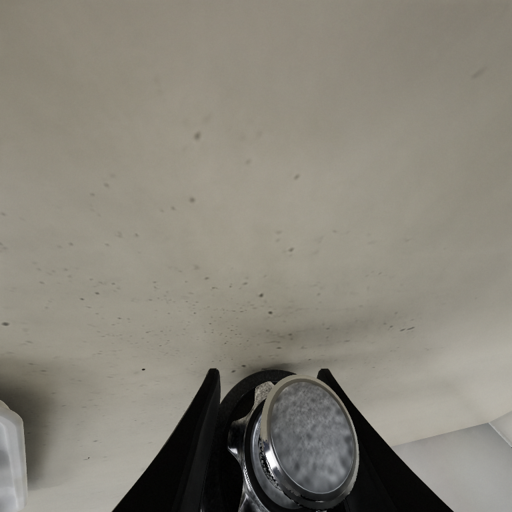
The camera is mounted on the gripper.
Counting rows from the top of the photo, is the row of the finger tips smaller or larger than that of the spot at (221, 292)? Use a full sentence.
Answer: The row number is larger for the finger tips.
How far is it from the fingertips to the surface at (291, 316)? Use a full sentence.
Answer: The distance from the fingertips to the surface at (291, 316) is 1.6 in.
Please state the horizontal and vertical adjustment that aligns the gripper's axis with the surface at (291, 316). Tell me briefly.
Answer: Move 0.6 in to the right and 1.2 in up.
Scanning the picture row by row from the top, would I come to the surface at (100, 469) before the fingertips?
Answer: No.
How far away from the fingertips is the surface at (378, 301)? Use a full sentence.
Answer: The distance from the fingertips to the surface at (378, 301) is 3.6 in.
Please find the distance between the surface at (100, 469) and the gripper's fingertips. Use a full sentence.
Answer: The gap between the jaw tips and the surface at (100, 469) is about 10.6 in.
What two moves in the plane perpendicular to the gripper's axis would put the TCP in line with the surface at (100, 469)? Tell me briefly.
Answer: Move 7.3 in to the left and 7.5 in down.
